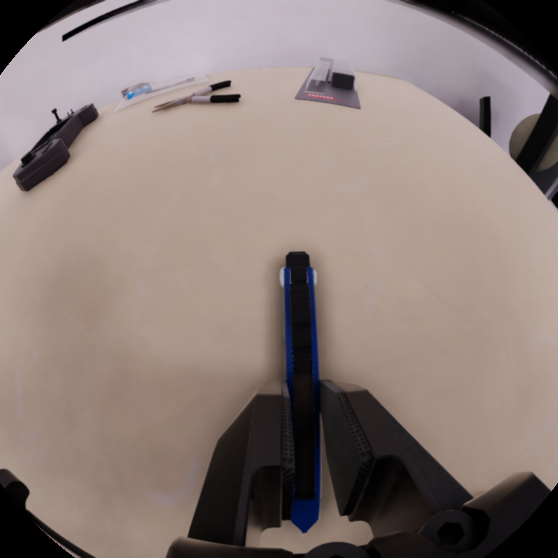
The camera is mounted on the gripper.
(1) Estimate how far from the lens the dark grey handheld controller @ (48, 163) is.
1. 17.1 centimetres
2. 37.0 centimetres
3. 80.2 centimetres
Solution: 1
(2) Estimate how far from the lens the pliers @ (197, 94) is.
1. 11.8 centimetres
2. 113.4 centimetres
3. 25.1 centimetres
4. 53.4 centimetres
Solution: 3
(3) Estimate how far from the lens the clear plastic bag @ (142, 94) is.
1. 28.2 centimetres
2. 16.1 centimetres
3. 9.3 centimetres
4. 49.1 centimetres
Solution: 1
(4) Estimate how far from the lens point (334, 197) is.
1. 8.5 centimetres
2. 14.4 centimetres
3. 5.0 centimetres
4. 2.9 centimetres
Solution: 2
